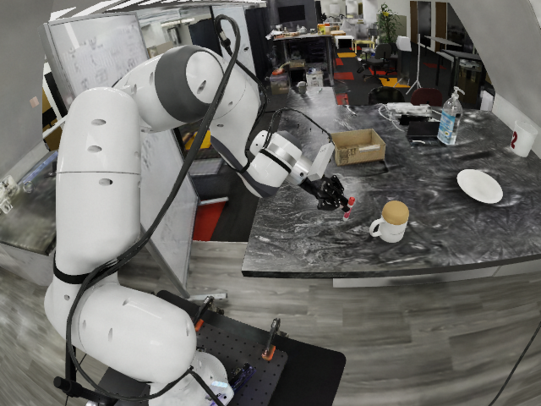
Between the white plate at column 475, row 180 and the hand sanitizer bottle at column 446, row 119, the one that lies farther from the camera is the hand sanitizer bottle.
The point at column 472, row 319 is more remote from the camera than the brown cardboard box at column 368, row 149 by 8.6 inches.
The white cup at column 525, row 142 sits 36.4 inches from the camera.
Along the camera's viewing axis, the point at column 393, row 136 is 49.8 inches out.
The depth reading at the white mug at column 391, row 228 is 29.2 inches.
